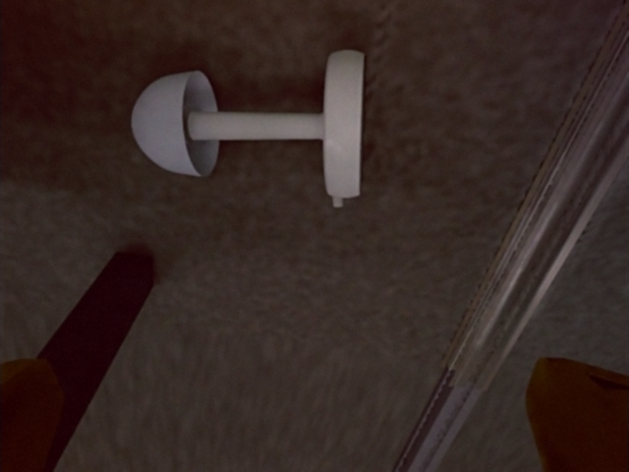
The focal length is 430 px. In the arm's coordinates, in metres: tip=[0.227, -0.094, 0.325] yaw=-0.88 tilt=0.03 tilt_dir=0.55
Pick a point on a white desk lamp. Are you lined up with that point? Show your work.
White desk lamp: at (180, 110)
Going straight down, the gripper lands at: (308, 75)
Offset right in the picture: about -0.099 m
Offset up in the picture: about -0.012 m
Picture right, in the arm's axes = (cos(yaw), sin(yaw)) = (cos(-0.88), sin(-0.88)) = (0.637, -0.771)
Picture up, in the arm's axes = (-sin(yaw), cos(yaw)) = (0.771, 0.637)
Move = offset right * picture right + offset up * picture up = -0.099 * (0.637, -0.771) + (-0.012) * (0.771, 0.637) = (-0.072, 0.069) m
Goal = tip + move = (0.227, -0.094) + (-0.072, 0.069) = (0.155, -0.025) m
Distance to move = sqrt((-0.072)^2 + 0.069^2) = 0.100 m
Lined up (within 0.02 m)? 0.100 >= 0.02, so no
